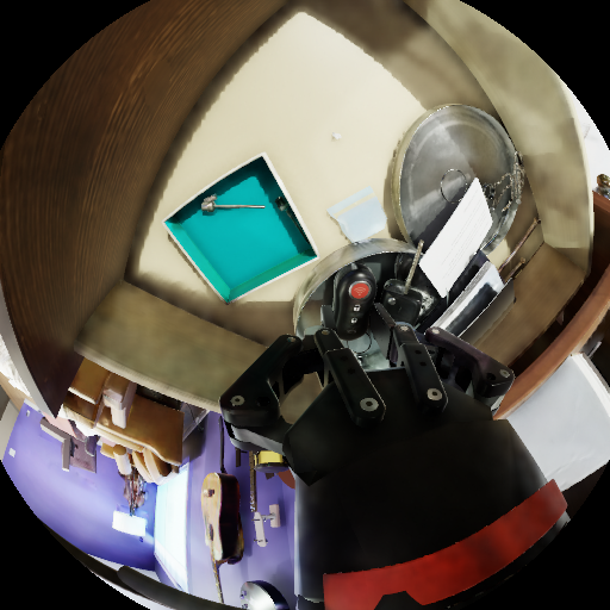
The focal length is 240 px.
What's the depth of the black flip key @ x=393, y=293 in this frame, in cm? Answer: 15.8 cm.
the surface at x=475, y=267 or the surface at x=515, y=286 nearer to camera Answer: The surface at x=475, y=267.
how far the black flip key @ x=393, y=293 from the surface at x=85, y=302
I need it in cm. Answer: 19.9 cm.
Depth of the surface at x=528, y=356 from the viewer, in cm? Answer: 33.1 cm.
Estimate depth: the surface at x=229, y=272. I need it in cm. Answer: 15.7 cm.
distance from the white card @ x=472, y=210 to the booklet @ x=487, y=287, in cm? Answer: 6.2 cm.
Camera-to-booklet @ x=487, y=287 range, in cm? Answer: 14.8 cm.
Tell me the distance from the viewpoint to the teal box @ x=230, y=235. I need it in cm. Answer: 14.1 cm.
